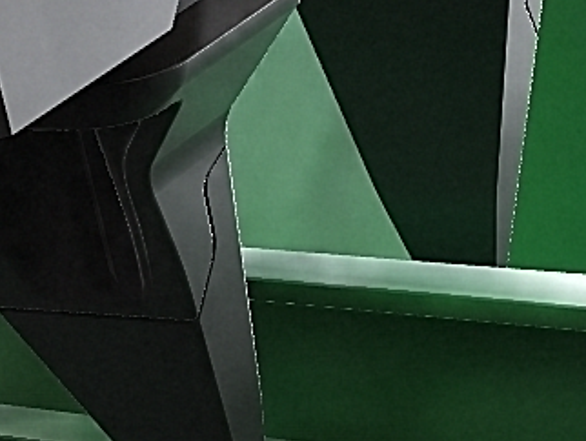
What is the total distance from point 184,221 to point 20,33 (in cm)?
5.6

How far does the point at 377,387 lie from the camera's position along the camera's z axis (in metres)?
0.329

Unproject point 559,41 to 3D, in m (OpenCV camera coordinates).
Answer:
(0.074, -0.050, 0.723)

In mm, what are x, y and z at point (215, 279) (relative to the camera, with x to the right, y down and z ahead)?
(-8, 6, 282)

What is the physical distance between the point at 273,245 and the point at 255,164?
0.079 feet

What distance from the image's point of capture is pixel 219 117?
0.896ft

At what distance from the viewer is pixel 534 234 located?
74.1 centimetres

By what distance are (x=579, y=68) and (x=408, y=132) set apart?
1.245 ft

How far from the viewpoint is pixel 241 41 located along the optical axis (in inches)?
9.99

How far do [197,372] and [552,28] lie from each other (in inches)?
17.72

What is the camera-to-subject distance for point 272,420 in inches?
13.34

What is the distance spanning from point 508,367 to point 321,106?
39.5 cm

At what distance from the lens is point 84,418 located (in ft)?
1.162

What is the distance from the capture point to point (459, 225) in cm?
34.9

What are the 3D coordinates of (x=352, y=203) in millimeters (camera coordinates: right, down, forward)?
(17, -5, 726)

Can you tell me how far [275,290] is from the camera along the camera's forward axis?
12.54 inches

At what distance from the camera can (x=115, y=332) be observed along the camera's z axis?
0.945ft
